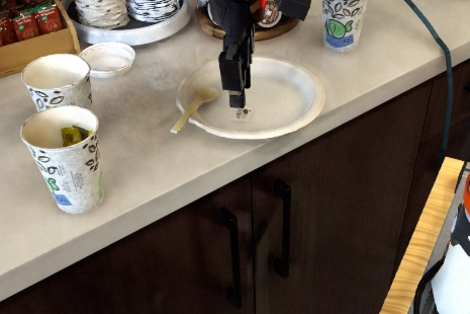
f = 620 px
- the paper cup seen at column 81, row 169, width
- Side to side, the width of the paper cup seen at column 81, row 169 is about 7.8 centimetres.
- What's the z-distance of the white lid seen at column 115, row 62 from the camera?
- The range from the camera to the white lid seen at column 115, row 62 is 104.2 centimetres.
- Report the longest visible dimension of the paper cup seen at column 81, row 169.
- In the real world, the longest dimension of the paper cup seen at column 81, row 169 is about 13.1 centimetres.
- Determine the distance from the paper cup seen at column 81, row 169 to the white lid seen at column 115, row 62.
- In the real scene, the paper cup seen at column 81, row 169 and the white lid seen at column 115, row 62 are separated by 37.3 centimetres, point to point.
